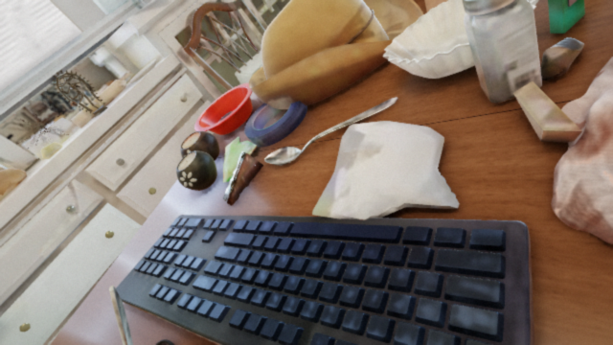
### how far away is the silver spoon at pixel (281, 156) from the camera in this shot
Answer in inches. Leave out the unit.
18.1

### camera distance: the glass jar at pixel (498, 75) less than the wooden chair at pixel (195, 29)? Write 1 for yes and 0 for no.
1

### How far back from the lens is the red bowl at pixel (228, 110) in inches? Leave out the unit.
27.3

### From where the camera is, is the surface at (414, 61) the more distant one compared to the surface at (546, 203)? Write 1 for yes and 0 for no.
1

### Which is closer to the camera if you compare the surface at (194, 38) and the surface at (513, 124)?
surface at (513, 124)

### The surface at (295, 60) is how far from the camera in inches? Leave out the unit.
19.5

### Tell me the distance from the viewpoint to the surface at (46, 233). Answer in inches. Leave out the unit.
50.1

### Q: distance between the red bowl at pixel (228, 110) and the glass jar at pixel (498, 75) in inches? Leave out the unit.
21.1

